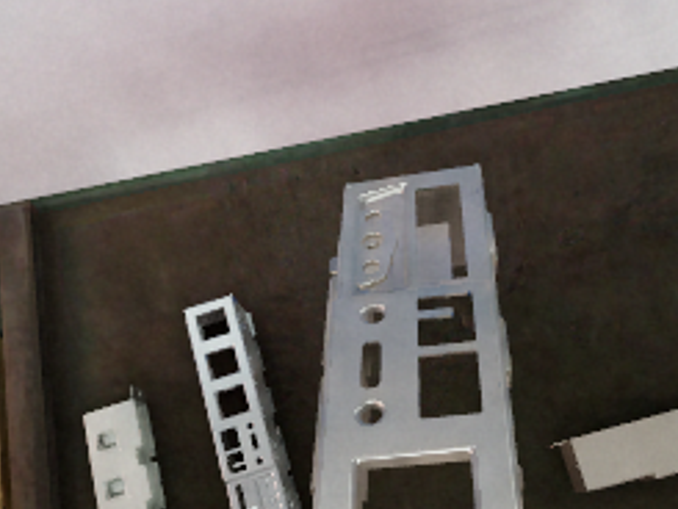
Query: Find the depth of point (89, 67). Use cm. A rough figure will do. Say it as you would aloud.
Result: fifty-nine centimetres
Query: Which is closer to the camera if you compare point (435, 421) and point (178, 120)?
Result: point (435, 421)
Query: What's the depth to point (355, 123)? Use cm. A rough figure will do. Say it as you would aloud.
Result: fifty-five centimetres
